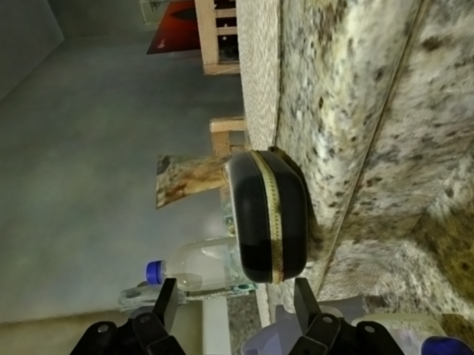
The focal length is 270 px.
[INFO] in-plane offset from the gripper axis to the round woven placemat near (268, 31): Right by 3.1 cm / up by 19.8 cm.
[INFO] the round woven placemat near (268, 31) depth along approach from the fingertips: 13.1 cm.
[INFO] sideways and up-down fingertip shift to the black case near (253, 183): Right by 1.3 cm / up by 6.3 cm.
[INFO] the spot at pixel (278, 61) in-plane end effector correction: Right by 3.8 cm / up by 16.4 cm.
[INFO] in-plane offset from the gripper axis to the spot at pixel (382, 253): Right by 16.2 cm / down by 3.0 cm.
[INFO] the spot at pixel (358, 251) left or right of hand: Right.
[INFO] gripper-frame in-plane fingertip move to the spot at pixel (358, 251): Right by 13.0 cm / down by 2.4 cm.
